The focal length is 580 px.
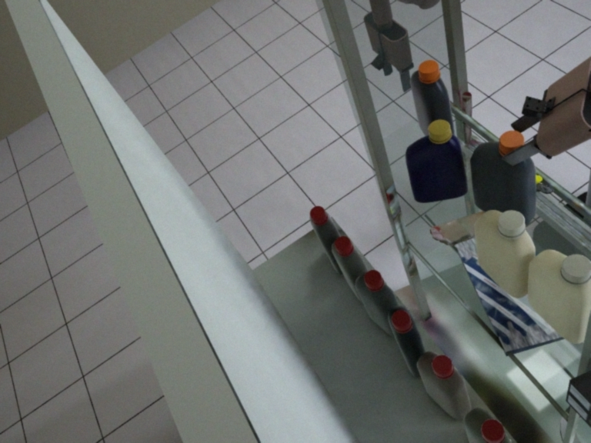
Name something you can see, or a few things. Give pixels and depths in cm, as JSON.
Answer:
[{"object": "dark blue bottle", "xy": [428, 172], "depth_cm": 123.4}]

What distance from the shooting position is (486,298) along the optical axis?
1.491m

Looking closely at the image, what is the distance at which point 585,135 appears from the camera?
877mm

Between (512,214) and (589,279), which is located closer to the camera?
(589,279)

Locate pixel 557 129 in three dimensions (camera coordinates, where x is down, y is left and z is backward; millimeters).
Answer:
(-143, -409, -904)

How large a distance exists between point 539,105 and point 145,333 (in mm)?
770

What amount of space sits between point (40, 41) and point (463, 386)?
998 millimetres

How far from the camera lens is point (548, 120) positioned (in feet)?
3.082

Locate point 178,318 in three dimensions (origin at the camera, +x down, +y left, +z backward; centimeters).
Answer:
(8.0, 9.7, -47.9)

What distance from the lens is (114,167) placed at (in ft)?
2.008

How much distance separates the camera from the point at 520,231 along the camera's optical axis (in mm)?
984

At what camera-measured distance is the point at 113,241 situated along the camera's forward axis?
1.808ft

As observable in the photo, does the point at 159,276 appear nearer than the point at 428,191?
Yes

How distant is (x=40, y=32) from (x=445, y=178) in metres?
0.823

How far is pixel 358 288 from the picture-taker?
1.382 metres

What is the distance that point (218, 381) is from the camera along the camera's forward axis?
0.435 meters

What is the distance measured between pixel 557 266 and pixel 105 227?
73.2 cm

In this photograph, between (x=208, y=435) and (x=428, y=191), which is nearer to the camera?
(x=208, y=435)
